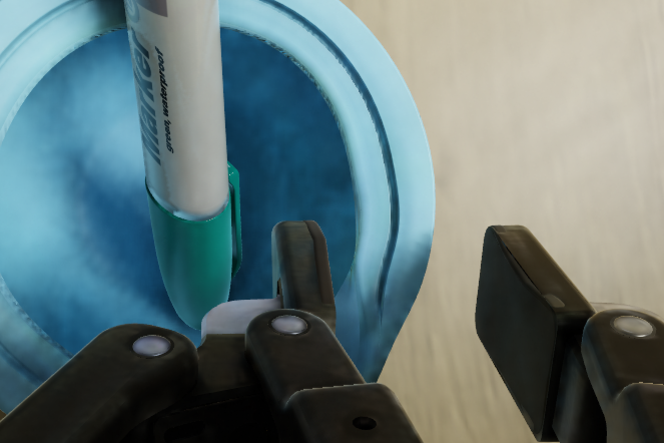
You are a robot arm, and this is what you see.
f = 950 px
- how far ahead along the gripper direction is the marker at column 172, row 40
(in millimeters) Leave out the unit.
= 8
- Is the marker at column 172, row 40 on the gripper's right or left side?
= left
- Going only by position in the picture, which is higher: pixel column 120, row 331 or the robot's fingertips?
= the robot's fingertips
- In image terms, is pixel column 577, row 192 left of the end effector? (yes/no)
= no
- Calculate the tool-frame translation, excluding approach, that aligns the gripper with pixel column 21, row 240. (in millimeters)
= 82 to the left, 19 down
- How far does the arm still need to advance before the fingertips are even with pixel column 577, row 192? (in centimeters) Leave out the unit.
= 8.5
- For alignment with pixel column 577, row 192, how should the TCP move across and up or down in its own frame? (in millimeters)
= 66 to the right, 16 down
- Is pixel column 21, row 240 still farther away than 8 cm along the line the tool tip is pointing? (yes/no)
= no
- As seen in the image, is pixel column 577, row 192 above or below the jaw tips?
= above
